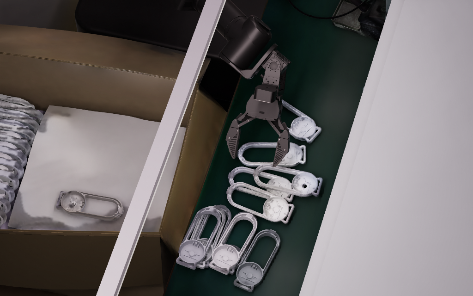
the white clip at (253,272) physical width: 7 centimeters.
